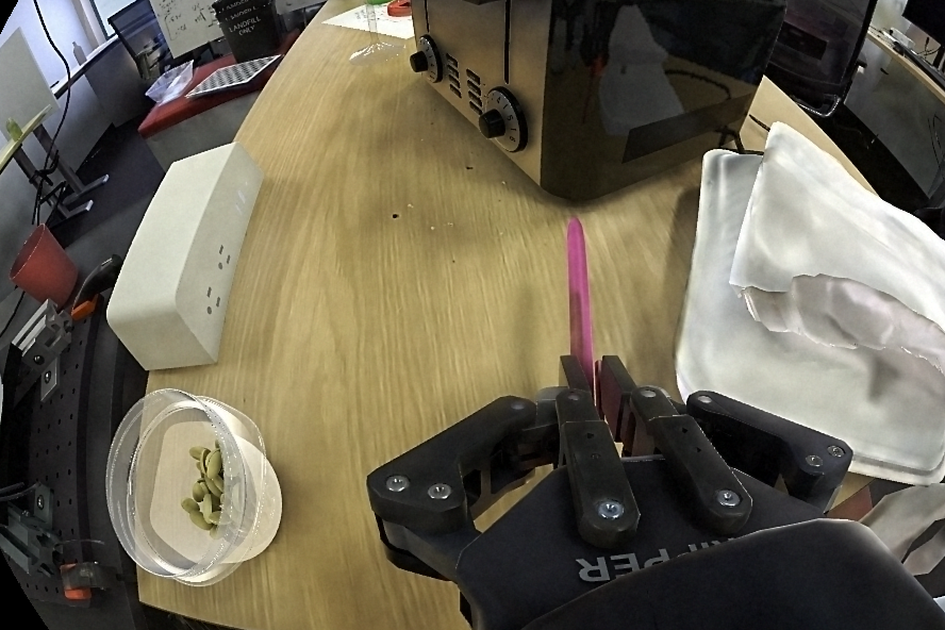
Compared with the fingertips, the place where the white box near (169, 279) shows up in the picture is higher.
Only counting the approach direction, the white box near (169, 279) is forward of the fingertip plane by 2 centimeters.
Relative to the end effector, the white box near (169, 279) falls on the left.
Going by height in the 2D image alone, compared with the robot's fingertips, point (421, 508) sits lower.
